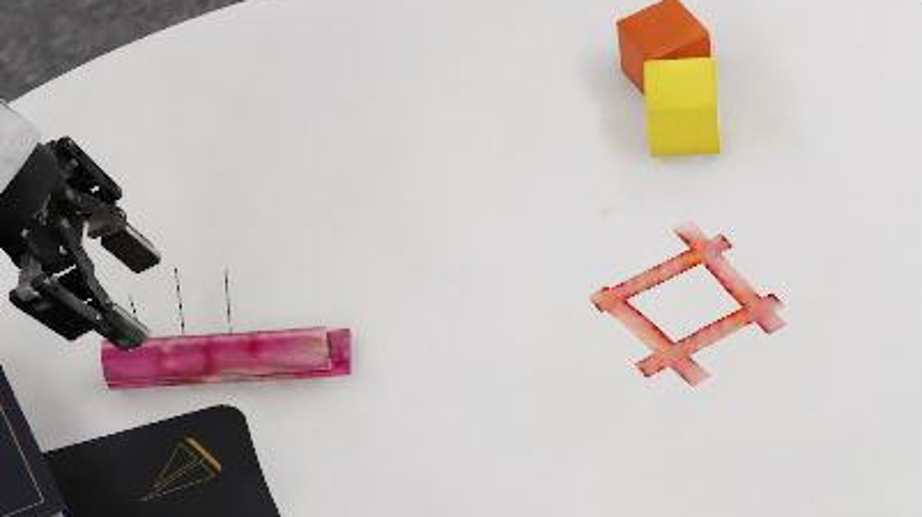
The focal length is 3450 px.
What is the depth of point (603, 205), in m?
2.40
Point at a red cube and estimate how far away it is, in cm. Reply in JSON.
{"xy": [688, 40], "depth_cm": 244.8}
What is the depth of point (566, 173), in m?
2.42
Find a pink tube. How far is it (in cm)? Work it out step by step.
Pixel: (311, 355)
Endpoints: (101, 363), (351, 349)
Apparent size = sqrt((351 - 101)^2 + (363 - 349)^2) = 250 px
Physical size: about 16.3 cm
Depth = focal length * physical size / apparent size = 3450 * 16.3 / 250 = 224.9 cm
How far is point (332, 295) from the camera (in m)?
2.35
